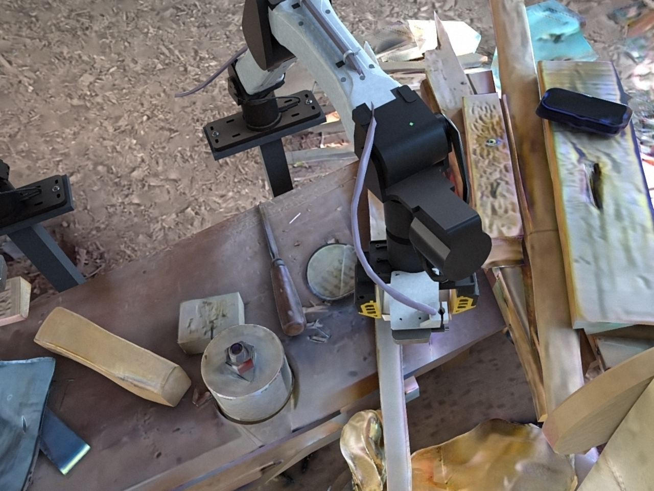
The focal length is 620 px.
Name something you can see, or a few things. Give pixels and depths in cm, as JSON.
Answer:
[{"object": "black case", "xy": [608, 113], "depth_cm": 85.1}, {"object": "medium rough wooden plank", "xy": [489, 153], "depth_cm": 91.3}, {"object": "yellow wooden bar", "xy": [141, 377], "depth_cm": 78.7}, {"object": "chisel", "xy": [293, 306], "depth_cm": 84.6}]

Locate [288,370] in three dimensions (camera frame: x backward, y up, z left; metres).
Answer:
(-0.802, -0.162, 0.049)

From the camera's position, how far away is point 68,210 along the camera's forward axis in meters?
1.046

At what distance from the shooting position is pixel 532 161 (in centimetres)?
88.7

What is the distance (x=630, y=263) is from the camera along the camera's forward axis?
29.33 inches

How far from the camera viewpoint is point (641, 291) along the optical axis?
723mm

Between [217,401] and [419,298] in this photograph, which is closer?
[419,298]

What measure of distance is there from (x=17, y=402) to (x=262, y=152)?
1.872 ft

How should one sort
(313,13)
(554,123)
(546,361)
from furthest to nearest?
1. (554,123)
2. (546,361)
3. (313,13)

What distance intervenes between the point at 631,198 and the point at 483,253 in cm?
33.0

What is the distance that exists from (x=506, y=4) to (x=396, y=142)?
678 millimetres

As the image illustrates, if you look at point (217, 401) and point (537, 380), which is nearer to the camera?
point (537, 380)

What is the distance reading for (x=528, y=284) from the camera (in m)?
0.818

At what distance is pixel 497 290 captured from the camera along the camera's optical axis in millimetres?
837

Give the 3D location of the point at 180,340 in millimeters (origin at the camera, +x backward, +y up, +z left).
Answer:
(-831, -127, 197)

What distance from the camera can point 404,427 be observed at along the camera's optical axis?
73.9cm

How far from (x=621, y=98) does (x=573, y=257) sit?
0.302 meters

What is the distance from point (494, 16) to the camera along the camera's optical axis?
1105 millimetres
